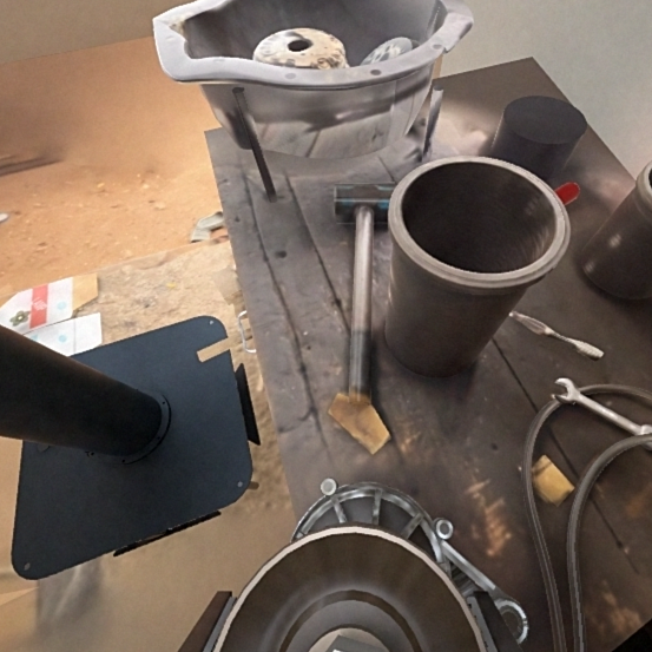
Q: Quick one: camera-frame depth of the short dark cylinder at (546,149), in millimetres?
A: Roughly 423 millimetres.
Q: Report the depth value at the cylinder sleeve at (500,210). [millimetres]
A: The cylinder sleeve at (500,210) sits about 260 millimetres away.
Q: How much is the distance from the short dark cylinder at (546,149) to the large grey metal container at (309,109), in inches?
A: About 12.8 inches, straight-line.
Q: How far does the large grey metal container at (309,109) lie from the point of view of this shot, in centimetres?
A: 37.1 centimetres, roughly.
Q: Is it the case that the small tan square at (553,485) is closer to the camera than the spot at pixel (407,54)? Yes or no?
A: Yes.
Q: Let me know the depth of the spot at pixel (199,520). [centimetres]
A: The camera is 89.7 centimetres from the spot at pixel (199,520).
